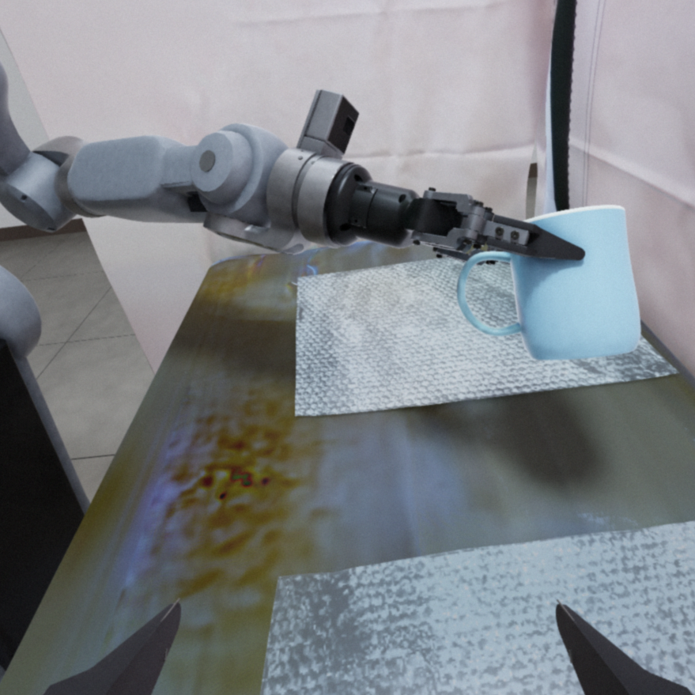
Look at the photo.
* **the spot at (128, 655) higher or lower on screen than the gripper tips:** lower
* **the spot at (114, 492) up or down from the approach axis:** down
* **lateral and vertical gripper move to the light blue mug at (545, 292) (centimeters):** right 12.0, up 7.8
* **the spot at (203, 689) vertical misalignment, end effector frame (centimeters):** down 17.9
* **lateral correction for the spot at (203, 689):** left
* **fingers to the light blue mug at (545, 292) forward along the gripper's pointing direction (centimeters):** 17.4
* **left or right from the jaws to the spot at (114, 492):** left
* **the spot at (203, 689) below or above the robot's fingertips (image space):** below
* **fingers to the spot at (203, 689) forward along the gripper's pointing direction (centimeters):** 15.1
